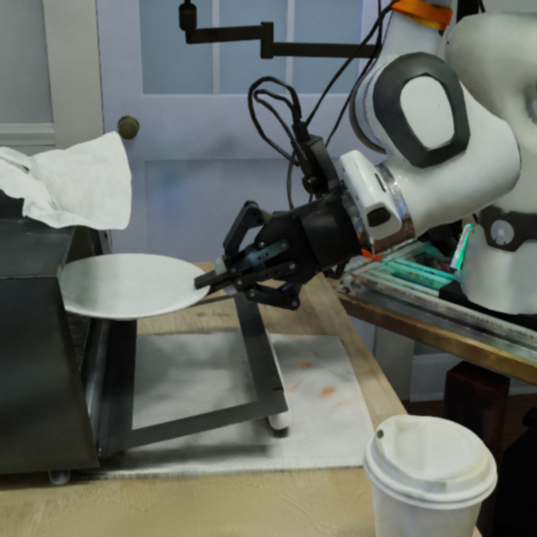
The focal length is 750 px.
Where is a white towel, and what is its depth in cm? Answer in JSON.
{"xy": [85, 175], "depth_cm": 76.0}
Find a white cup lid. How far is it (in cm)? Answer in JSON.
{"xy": [414, 476], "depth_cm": 50.3}
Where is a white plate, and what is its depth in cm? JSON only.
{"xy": [133, 284], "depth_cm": 82.0}
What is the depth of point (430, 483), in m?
0.499
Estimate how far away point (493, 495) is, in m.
1.157
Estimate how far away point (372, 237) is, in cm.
74.7
